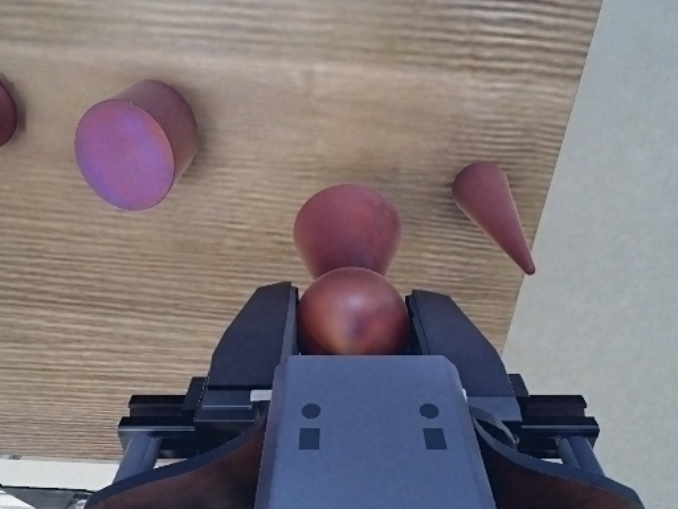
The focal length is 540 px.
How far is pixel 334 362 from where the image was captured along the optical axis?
0.083 metres

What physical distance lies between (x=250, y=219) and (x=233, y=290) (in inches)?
1.59

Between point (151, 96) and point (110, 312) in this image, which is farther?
point (110, 312)

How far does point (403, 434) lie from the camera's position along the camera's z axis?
7.1 centimetres

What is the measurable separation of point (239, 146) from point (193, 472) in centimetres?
16.6

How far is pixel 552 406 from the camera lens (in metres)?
0.118

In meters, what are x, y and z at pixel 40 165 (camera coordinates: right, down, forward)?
(-0.131, -0.039, 0.238)

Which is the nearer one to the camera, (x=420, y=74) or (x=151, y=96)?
(x=151, y=96)

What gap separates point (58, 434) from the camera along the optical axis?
0.313 m

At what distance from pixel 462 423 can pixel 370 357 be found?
0.018 metres

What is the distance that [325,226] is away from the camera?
0.574ft

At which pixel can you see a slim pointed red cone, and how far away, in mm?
(484, 184), 224 mm

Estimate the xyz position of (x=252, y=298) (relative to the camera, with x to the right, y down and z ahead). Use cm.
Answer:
(-2.3, 1.2, 14.1)

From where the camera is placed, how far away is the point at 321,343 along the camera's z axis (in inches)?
5.27

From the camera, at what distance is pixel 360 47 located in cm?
21.7

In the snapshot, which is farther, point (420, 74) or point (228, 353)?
point (420, 74)

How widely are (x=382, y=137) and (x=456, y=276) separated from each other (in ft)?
0.262

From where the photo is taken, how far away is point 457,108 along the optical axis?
22.9 cm
